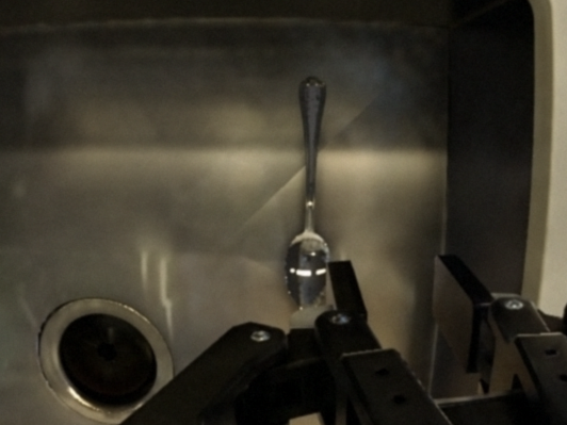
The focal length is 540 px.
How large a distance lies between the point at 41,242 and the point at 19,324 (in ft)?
0.26

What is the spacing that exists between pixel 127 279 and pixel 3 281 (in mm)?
113

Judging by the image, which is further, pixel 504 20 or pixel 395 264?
pixel 395 264

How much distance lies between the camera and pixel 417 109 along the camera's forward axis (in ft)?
1.29

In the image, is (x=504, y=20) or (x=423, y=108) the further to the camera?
(x=423, y=108)

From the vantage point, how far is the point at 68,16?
0.35 m

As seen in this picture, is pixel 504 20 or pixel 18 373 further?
pixel 18 373

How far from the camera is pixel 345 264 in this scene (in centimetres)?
16.0

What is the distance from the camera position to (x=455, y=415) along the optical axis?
3.53 inches

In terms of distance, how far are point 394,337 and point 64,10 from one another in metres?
0.35

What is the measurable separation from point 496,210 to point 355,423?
0.24 meters

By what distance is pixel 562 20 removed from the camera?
0.22 metres

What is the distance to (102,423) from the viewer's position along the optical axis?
443mm

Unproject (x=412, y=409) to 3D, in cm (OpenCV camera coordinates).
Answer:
(2.0, 3.1, 8.1)

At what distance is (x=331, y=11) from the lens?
0.35m

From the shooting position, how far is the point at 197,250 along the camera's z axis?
16.30 inches

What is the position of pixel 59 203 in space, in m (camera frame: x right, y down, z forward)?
(-0.178, -0.005, 0.406)
